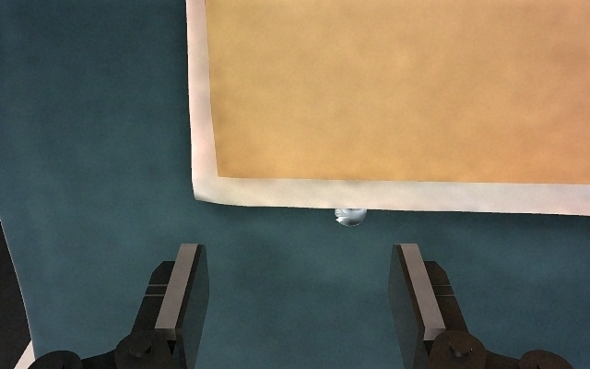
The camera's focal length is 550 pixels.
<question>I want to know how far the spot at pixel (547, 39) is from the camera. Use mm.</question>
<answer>150</answer>
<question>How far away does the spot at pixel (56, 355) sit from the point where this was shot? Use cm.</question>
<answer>12.5</answer>
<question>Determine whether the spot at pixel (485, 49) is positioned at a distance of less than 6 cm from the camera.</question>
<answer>nope</answer>
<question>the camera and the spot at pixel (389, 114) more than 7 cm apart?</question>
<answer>yep</answer>
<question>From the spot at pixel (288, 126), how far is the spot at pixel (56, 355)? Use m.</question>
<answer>0.086</answer>
